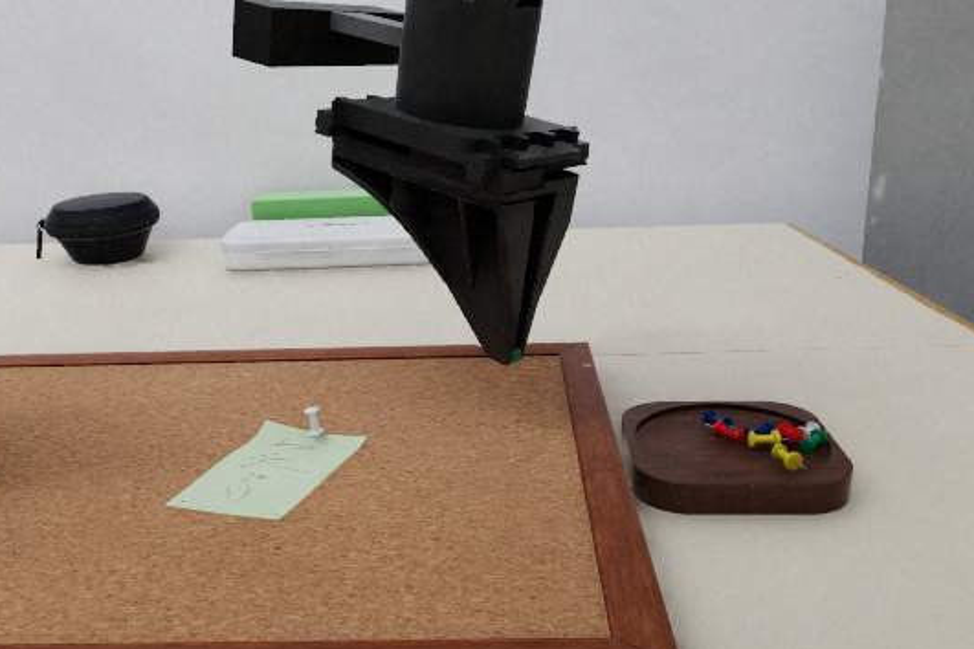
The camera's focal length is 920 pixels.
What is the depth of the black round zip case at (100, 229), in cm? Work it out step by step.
Actual size: about 10.2 cm
Opposite edges: (37, 229), (151, 229)
Size in the image = 151 - 37 = 114 px
Depth = focal length * actual size / size in the image = 920 * 10.2 / 114 = 82.3 cm
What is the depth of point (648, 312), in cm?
64.7
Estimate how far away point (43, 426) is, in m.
0.444
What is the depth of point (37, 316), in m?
0.684
